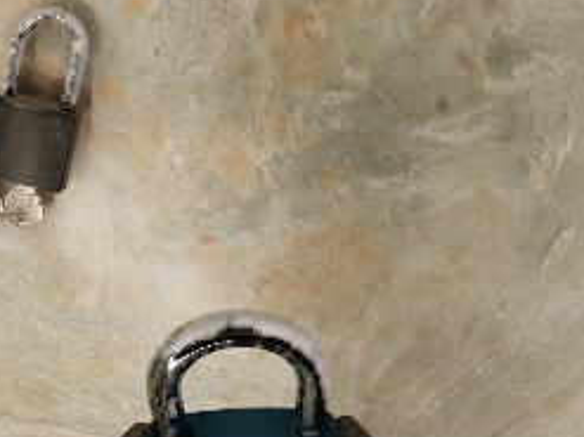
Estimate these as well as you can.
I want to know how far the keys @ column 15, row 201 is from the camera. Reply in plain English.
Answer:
The z-distance from the camera to the keys @ column 15, row 201 is 5.7 inches.
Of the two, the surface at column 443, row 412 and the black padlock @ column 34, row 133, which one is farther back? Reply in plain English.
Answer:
Given the surface at column 443, row 412 and the black padlock @ column 34, row 133, the farther one from the lens is the surface at column 443, row 412.
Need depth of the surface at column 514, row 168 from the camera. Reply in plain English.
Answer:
The distance between the lens and the surface at column 514, row 168 is 6.4 inches.
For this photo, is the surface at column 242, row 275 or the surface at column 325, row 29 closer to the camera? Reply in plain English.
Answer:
Depth-wise, of the surface at column 242, row 275 and the surface at column 325, row 29, the nearer is the surface at column 325, row 29.
